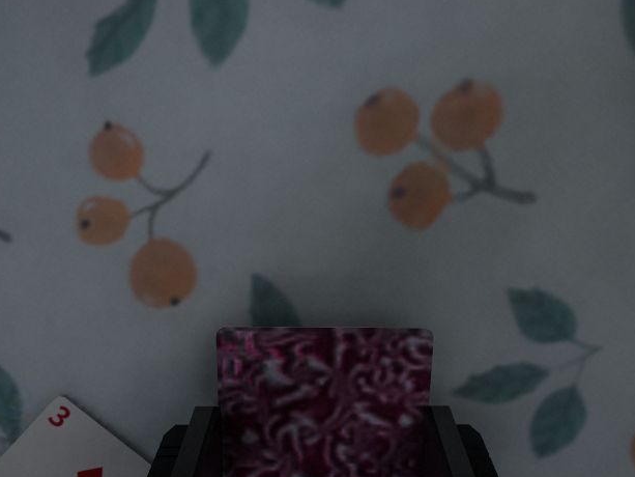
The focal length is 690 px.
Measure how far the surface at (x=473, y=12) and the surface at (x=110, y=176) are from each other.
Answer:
11.7 cm
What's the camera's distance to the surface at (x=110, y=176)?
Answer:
Estimated at 21.1 cm.
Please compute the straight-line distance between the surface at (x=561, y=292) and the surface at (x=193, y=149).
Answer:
Estimated: 12.2 cm.
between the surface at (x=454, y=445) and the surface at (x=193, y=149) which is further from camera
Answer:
Farther: the surface at (x=193, y=149)
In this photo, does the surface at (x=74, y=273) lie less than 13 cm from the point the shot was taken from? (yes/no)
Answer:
No
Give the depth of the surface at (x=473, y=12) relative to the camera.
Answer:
19.7 cm, roughly.
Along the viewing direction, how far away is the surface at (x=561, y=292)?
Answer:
21.7 cm from the camera.
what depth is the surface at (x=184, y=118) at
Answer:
Somewhere near 20.6 cm.
